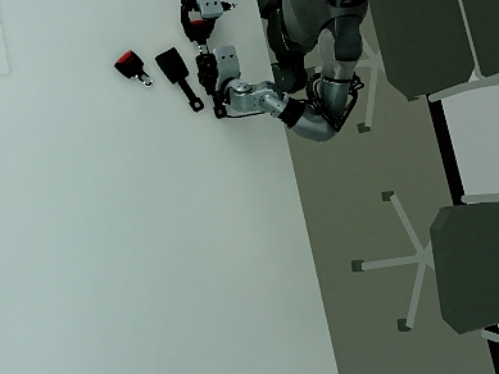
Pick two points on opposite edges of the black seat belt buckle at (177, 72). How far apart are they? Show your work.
Physical size ≈ 15.8 cm
Edges: (164, 52), (202, 109)
Apparent size = √((202 − 164)² + (109 − 52)²) = 69 px
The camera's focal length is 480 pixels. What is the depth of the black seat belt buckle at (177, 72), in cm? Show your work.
Distance = focal length × physical size ÷ apparent size = 480 × 15.8 ÷ 69 = 109.9 cm
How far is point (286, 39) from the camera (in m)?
1.291
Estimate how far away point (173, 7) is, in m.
1.158
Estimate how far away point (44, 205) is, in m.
0.965
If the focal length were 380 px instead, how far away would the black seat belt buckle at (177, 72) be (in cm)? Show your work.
Distance = focal length × physical size ÷ apparent size = 380 × 15.8 ÷ 69 = 87.0 cm
